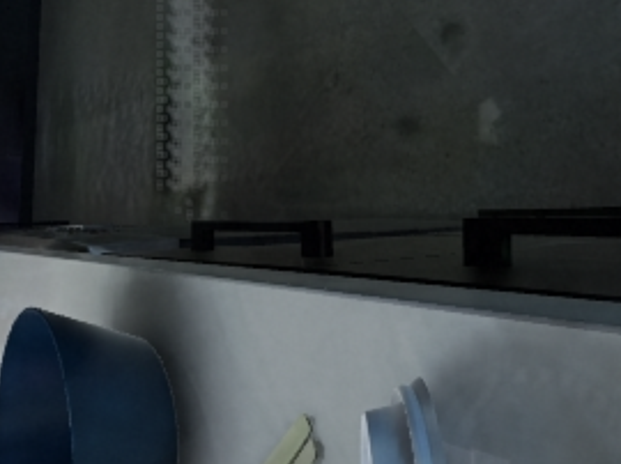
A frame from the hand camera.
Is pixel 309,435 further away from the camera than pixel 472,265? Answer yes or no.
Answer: no
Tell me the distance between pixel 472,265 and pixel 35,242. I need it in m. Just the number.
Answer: 0.649
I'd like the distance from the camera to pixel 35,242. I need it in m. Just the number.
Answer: 0.855
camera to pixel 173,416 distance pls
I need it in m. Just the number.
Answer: 0.415
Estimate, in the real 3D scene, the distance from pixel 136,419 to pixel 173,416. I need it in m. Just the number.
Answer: 0.028
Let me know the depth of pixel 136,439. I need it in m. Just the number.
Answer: 0.388
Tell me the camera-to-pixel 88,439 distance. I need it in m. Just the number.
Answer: 0.363
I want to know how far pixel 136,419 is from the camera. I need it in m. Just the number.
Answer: 0.392
